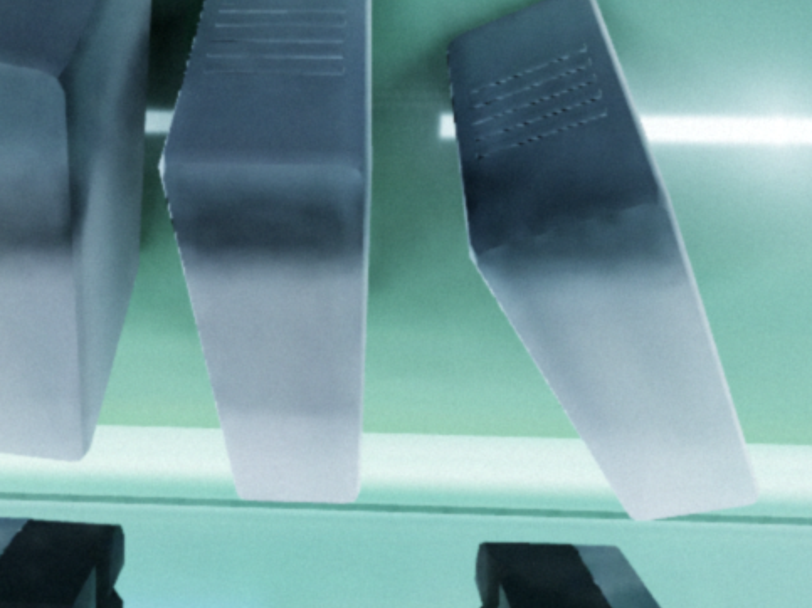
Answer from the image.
the spot at (x=811, y=4) forward separation from the jaw tips along the approach axis	6.0 centimeters
the spot at (x=340, y=513) approach depth from fingertips	21.5 centimeters
gripper-frame vertical shift to the spot at (x=811, y=4)	Up by 7.4 centimeters
the spot at (x=811, y=4) left-right offset from the jaws	Right by 9.1 centimeters
